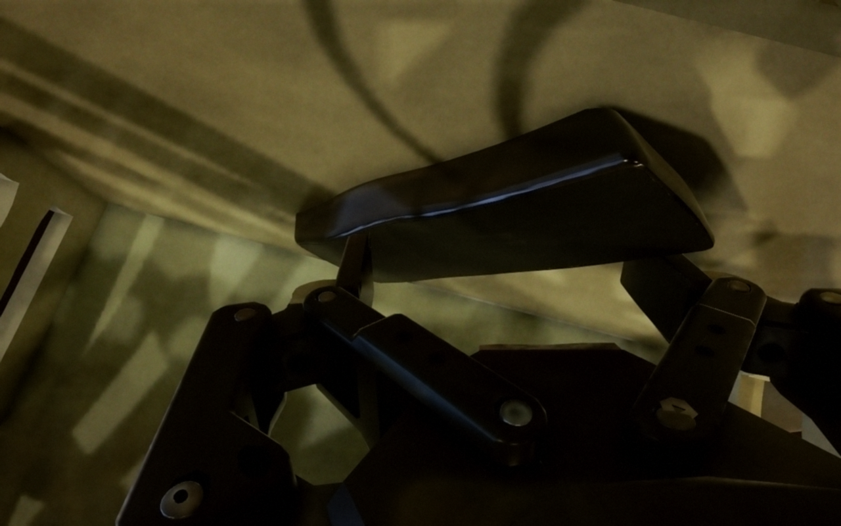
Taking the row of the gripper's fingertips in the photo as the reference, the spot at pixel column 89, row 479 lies below it.
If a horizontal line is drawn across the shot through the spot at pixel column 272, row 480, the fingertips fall above it.
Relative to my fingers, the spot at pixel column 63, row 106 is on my left.
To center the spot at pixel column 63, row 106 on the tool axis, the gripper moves 16.2 cm left and 4.2 cm up.
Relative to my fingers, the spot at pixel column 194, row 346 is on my left.
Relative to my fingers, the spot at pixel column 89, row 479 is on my left.
